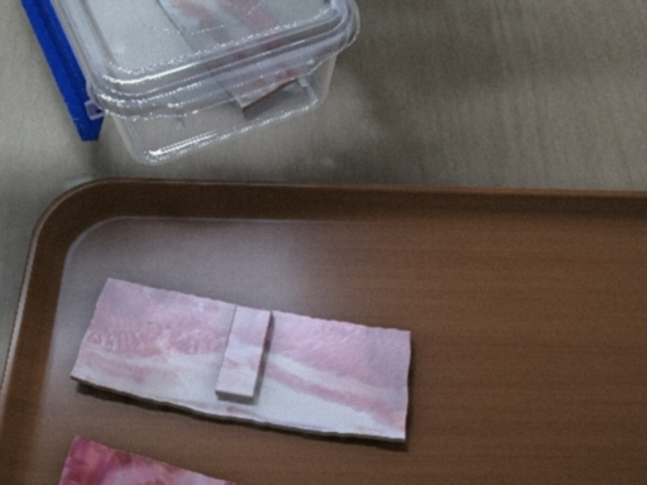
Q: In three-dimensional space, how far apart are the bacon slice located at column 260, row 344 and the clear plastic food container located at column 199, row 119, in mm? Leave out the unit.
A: 123
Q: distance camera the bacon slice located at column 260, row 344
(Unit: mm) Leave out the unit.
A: 417
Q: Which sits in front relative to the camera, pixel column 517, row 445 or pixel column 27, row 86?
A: pixel column 517, row 445
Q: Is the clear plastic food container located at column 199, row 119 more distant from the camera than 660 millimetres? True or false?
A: false
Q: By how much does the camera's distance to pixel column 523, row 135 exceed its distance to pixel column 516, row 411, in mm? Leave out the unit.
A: 90
